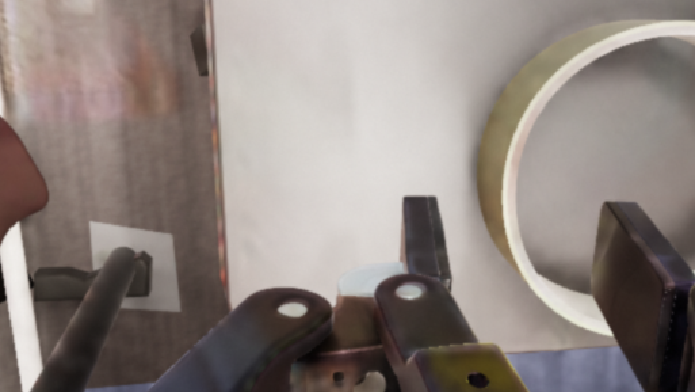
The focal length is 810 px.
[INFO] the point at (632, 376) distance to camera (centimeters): 120
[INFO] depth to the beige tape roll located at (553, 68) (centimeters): 20
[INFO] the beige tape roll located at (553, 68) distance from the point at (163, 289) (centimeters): 94
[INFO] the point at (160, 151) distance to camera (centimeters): 105
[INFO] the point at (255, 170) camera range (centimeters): 22
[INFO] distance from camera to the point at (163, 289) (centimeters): 108
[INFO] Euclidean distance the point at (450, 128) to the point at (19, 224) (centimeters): 93
